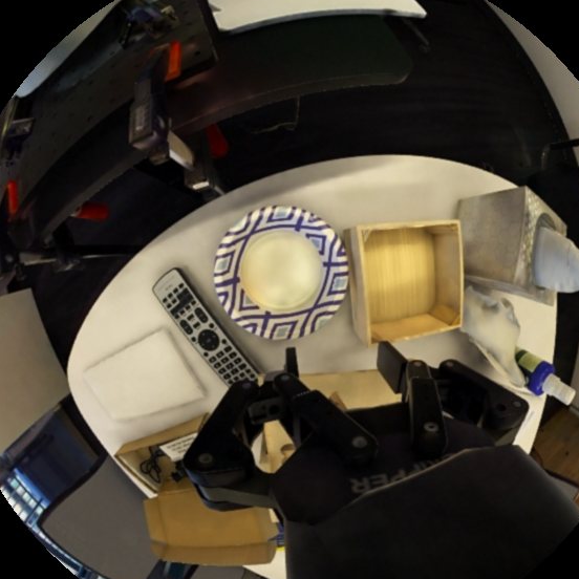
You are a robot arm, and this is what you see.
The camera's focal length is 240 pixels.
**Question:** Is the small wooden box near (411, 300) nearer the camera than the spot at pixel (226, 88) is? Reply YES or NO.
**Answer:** NO

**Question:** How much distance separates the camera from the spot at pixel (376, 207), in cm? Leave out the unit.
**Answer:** 28.7

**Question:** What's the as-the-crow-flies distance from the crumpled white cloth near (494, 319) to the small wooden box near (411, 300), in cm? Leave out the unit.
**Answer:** 12.6

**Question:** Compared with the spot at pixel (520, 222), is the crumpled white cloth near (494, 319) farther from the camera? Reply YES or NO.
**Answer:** YES

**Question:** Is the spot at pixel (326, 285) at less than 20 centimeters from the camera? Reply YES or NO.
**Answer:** NO

